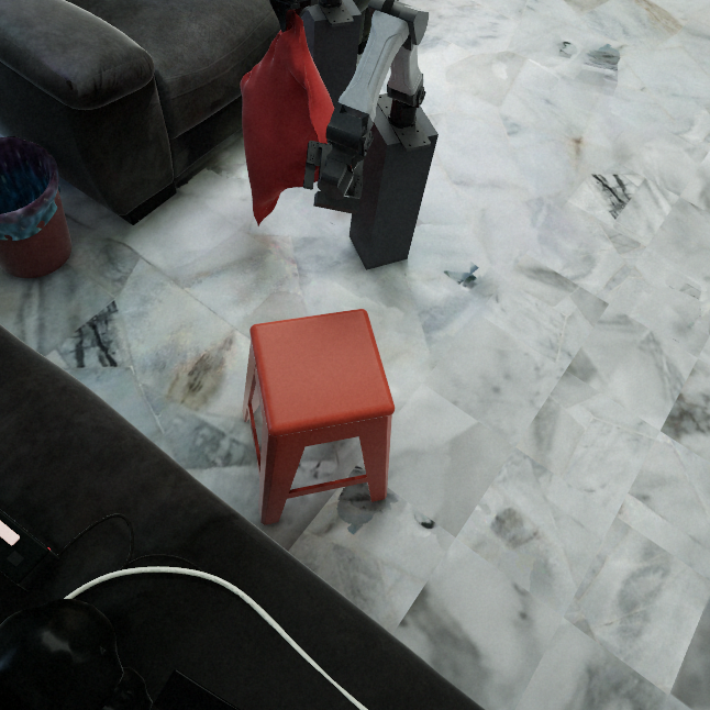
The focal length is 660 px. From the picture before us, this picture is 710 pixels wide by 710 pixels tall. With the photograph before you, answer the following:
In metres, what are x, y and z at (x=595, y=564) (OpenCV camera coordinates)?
(0.593, 0.516, 1.621)

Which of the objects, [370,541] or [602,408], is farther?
[602,408]

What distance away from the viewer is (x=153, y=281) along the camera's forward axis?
1.922m

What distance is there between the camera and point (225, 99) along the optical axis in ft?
6.373

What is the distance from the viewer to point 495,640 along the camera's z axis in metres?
1.515

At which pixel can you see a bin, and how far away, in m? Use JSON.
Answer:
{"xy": [54, 243], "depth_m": 1.827}

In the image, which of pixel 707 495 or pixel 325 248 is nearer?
pixel 707 495

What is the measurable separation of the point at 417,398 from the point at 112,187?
1.011m

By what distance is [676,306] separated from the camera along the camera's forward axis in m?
2.053

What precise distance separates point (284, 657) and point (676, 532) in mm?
1139

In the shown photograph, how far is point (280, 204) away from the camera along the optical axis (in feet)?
6.930

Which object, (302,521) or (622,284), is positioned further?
(622,284)

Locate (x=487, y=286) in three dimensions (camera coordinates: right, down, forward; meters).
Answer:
(0.409, -0.212, 2.024)

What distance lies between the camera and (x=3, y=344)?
128.9cm

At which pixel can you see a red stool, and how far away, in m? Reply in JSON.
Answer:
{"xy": [328, 369], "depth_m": 1.303}

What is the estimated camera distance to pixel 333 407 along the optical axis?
1263mm

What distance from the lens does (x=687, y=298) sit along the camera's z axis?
6.800ft

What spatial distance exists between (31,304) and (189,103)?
705mm

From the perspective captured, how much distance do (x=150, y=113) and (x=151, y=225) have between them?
0.366 meters
